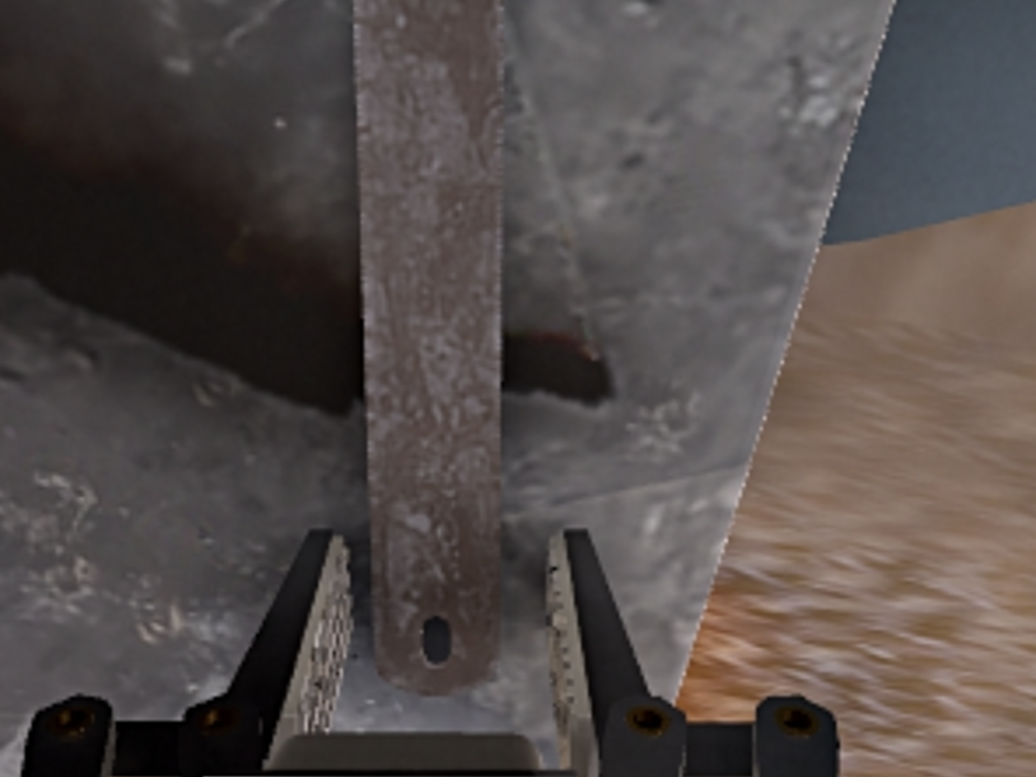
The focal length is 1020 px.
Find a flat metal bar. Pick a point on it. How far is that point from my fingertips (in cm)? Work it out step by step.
Where the fingertips would meet: at (449, 586), depth: about 20.0 cm
Flat metal bar: at (449, 516), depth: about 19.2 cm
Forward = object depth - fingertip depth = 19.2 - 20.0 = -0.8 cm
Right of the fingertips: about 0.0 cm
Down from the fingertips: about -1.5 cm
Total distance = sqrt(forward^2 + right^2 + down^2) = sqrt((-0.8)^2 + 0.0^2 + (-1.5)^2) = 1.7 cm
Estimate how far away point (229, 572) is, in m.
0.202
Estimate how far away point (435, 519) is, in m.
0.192
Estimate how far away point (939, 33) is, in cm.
43.5
